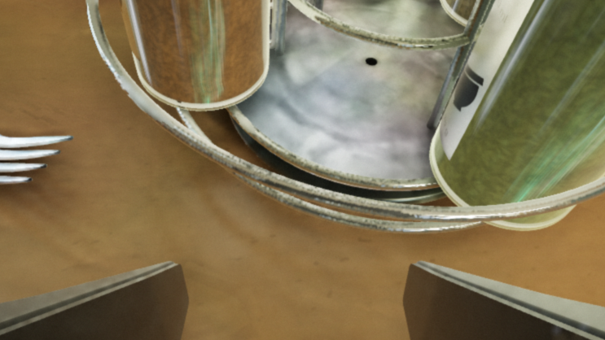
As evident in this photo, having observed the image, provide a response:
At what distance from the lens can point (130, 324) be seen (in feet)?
0.211

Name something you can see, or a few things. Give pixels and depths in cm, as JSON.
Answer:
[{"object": "fork", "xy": [1, 139], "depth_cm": 15.4}]

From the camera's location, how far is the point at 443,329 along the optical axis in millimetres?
70

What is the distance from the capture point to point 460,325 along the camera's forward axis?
63 mm

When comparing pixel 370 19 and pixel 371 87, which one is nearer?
pixel 371 87

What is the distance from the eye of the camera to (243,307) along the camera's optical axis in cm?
13.3

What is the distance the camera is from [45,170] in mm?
155

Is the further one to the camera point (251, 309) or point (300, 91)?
point (300, 91)

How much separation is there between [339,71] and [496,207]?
0.303 ft

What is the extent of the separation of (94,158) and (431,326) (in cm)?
12.6

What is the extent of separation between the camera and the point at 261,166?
16.3 centimetres

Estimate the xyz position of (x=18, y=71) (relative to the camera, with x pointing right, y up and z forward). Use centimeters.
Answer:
(-10.8, 3.8, 18.1)

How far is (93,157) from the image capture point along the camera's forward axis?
160mm

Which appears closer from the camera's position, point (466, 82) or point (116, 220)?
point (466, 82)

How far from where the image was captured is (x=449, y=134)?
12.7cm

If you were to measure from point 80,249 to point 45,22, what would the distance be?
0.113 metres

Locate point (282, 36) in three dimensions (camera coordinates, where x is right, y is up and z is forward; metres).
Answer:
(-0.007, 0.048, 0.171)
